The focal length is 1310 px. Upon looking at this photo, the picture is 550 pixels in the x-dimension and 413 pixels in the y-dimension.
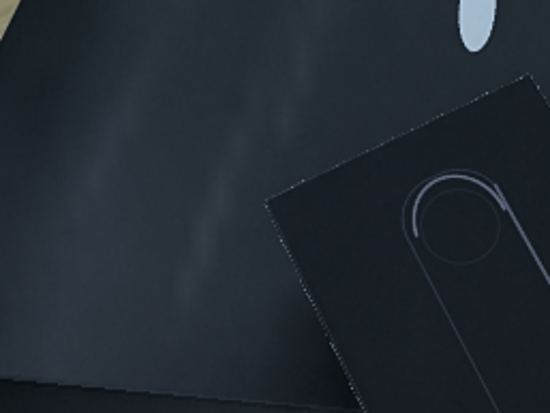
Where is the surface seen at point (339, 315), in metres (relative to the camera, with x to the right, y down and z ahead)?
(0.020, 0.034, 0.414)

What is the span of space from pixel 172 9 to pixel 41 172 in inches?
4.58

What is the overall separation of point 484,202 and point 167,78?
217mm

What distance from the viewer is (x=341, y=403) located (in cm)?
46.0

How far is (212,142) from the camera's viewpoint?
1.836 ft

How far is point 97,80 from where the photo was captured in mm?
598

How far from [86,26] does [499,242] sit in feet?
0.94

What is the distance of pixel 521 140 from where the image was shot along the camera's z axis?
0.42m

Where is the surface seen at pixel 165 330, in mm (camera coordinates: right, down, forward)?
(-41, 47, 492)

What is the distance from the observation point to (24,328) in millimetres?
502

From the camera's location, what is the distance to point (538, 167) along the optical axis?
42.0 cm

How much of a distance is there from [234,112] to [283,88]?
2.5cm

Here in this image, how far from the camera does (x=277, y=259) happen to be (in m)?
0.51

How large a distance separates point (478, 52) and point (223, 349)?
0.19 meters

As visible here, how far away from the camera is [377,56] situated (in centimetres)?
58.4

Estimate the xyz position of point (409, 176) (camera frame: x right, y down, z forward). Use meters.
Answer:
(0.043, -0.010, 0.425)

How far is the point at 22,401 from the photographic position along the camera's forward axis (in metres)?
0.49
